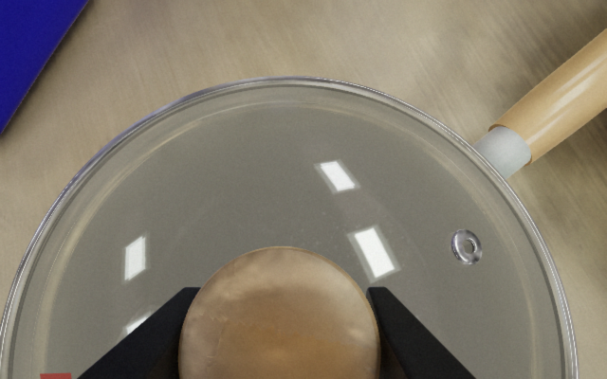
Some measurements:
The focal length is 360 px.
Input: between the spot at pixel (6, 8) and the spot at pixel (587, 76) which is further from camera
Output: The spot at pixel (6, 8).
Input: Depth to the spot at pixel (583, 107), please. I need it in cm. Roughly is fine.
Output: 13 cm.
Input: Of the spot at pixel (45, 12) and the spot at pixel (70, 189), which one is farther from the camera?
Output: The spot at pixel (45, 12).
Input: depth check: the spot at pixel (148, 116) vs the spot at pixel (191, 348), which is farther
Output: The spot at pixel (148, 116).
